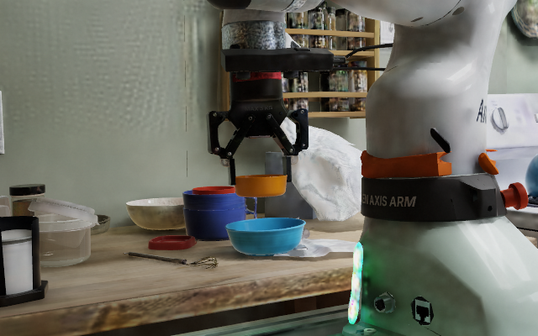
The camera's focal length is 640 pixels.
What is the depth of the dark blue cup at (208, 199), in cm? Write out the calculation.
Physical size ≈ 12.2 cm
Edge pixels: (182, 196), (256, 207)
Size in pixels = √((256 - 182)² + (207 - 196)²) = 75 px
Depth = focal length × physical size / size in pixels = 640 × 12.2 / 75 = 104.1 cm
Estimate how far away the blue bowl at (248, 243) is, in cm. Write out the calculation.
Physical size ≈ 10.3 cm
Edge pixels: (228, 236), (301, 236)
Size in pixels = 301 - 228 = 73 px
Depth = focal length × physical size / size in pixels = 640 × 10.3 / 73 = 90.3 cm
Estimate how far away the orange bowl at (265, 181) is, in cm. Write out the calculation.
Physical size ≈ 7.1 cm
Edge pixels: (234, 186), (285, 186)
Size in pixels = 285 - 234 = 51 px
Depth = focal length × physical size / size in pixels = 640 × 7.1 / 51 = 89.1 cm
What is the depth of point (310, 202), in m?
1.124
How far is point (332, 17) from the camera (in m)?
1.373
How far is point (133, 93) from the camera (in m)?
1.227
